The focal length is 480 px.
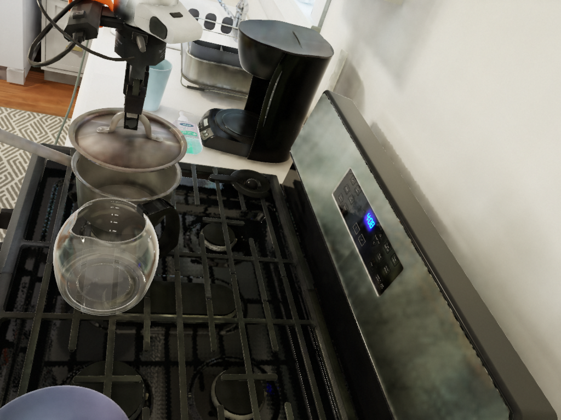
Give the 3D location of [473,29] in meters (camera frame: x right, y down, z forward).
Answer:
(0.327, -0.306, 0.819)

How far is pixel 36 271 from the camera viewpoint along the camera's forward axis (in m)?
0.812

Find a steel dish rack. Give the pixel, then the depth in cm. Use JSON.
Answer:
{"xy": [231, 77], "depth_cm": 142.9}

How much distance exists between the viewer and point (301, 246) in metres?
1.053

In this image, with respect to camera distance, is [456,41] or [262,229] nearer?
[456,41]

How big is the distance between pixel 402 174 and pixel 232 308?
0.426m

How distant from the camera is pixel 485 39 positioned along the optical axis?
31.04 inches

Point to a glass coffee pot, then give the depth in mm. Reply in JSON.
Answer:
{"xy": [101, 279], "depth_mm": 673}

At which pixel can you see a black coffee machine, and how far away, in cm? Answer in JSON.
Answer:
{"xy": [260, 131], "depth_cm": 122.1}

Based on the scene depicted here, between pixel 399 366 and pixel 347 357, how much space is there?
0.169 metres

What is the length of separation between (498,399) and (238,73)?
3.745ft

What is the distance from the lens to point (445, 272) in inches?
26.20

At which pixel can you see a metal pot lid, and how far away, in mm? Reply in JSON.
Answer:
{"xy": [95, 143], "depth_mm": 790}

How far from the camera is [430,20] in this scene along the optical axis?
93.8 centimetres

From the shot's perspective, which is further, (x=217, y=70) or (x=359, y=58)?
(x=217, y=70)

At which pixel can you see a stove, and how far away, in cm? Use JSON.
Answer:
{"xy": [293, 241], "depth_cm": 101.0}

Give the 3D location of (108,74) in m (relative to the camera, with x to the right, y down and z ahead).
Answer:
(-0.498, -0.392, 1.395)

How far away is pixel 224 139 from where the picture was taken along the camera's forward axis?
1.235m

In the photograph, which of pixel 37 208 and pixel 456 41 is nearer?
pixel 456 41

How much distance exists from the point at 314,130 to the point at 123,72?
0.706m

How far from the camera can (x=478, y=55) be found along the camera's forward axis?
801 millimetres

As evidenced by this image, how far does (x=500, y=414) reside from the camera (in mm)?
521
